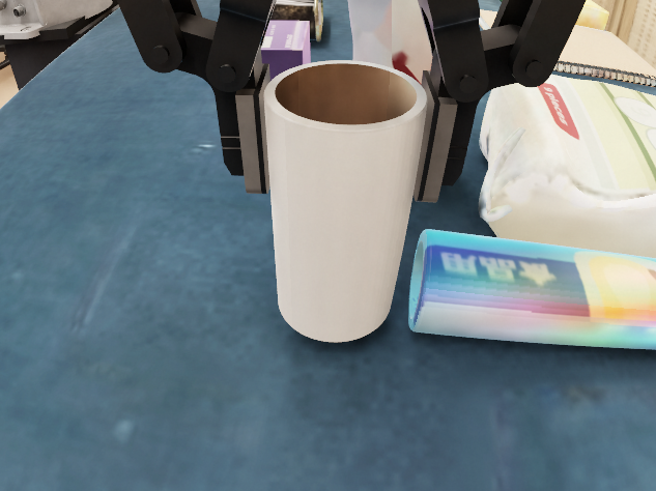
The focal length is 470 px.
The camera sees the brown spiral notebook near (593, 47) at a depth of 0.44m.
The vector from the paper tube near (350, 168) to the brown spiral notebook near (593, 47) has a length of 0.51m.
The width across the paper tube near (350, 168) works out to 0.04m.
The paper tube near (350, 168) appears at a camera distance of 0.12m.
